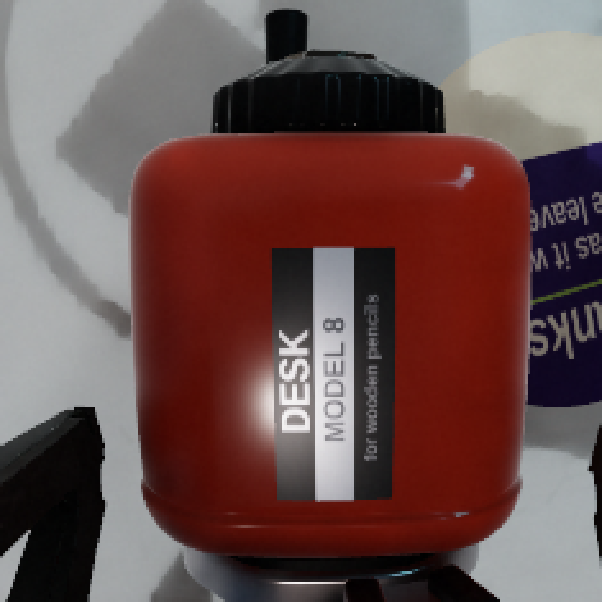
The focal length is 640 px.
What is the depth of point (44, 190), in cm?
19.5
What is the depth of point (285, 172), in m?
0.082
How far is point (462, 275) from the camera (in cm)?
8.3
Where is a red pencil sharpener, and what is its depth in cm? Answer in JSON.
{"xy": [357, 206], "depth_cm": 8.2}
